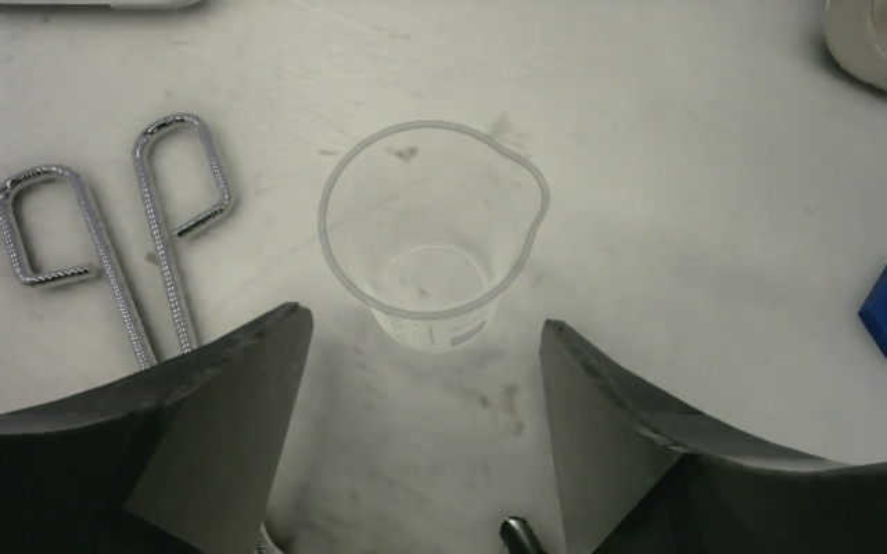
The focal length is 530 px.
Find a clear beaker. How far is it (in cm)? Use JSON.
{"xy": [422, 237], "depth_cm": 18.0}
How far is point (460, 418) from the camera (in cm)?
16.4
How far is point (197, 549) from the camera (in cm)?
9.3
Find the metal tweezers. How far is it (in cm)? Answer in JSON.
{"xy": [527, 542], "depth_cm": 15.0}
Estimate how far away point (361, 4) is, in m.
0.22
